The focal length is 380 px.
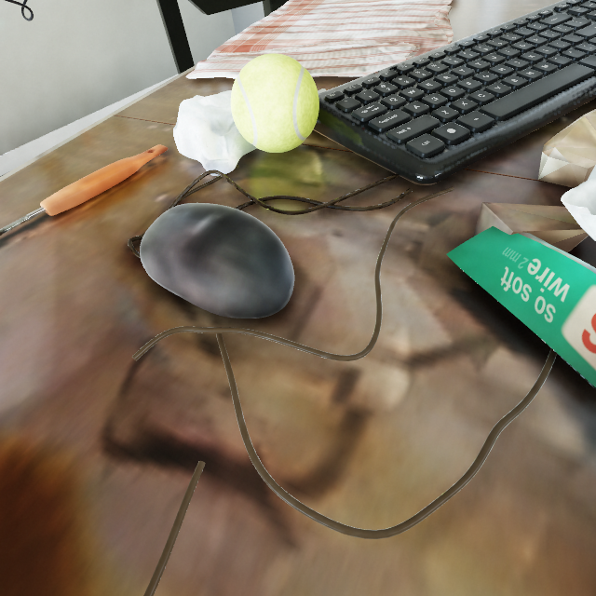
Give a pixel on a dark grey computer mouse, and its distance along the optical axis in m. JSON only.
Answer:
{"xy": [224, 263], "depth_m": 0.176}

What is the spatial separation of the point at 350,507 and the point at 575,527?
0.07 m

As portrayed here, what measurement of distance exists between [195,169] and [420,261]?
192mm

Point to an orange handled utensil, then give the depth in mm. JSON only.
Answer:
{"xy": [124, 169], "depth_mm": 290}

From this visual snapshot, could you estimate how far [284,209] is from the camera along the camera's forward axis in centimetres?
24.8

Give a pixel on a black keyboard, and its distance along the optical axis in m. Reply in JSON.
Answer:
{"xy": [428, 100], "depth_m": 0.285}

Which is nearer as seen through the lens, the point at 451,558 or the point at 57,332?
the point at 451,558

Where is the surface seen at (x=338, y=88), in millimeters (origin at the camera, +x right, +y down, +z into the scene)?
(34, -174, 312)

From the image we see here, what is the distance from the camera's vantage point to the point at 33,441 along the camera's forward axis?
6.20 inches

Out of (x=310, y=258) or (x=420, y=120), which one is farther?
(x=420, y=120)

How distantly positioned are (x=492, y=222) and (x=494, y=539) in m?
0.14

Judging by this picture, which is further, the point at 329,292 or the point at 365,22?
the point at 365,22

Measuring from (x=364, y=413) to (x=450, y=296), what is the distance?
0.07 metres

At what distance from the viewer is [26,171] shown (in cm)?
32.8

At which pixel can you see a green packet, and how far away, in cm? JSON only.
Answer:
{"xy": [547, 297], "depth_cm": 15.6}

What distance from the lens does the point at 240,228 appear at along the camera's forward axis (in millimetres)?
187

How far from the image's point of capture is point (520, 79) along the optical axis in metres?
0.29

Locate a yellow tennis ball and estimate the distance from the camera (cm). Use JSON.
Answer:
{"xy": [264, 101], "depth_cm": 25.1}

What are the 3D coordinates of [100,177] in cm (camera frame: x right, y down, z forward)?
(-14.7, -9.0, 28.1)

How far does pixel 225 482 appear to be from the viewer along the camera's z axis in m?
0.14

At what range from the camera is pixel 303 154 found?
0.29m

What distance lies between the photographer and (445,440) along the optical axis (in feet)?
0.46
